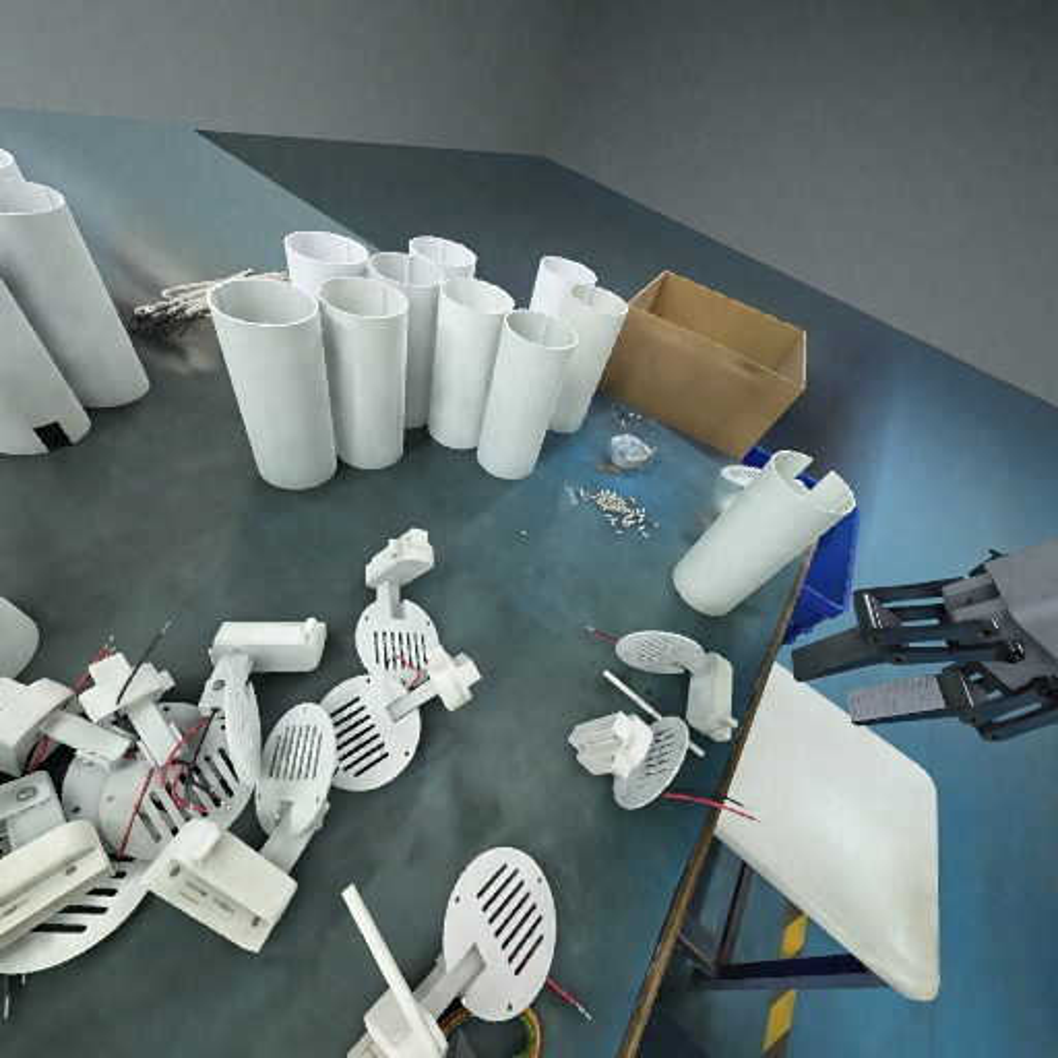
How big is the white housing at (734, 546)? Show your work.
Physical size ~ 18.0 cm
Opposite edges: (679, 592), (806, 487)
Apparent size = sqrt((806 - 679)**2 + (592 - 487)**2) = 165 px
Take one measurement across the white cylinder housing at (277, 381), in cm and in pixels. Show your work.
Physical size ~ 8.5 cm
Opposite edges: (235, 394), (324, 367)
Apparent size = sqrt((324 - 235)**2 + (394 - 367)**2) = 93 px
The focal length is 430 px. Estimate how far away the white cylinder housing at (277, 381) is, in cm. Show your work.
Distance = focal length * physical size / apparent size = 430 * 8.5 / 93 = 39.3 cm
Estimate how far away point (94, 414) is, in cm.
48.9
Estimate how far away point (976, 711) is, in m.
0.246
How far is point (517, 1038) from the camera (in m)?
0.269
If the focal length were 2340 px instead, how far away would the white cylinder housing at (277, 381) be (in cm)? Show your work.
Distance = focal length * physical size / apparent size = 2340 * 8.5 / 93 = 213.9 cm
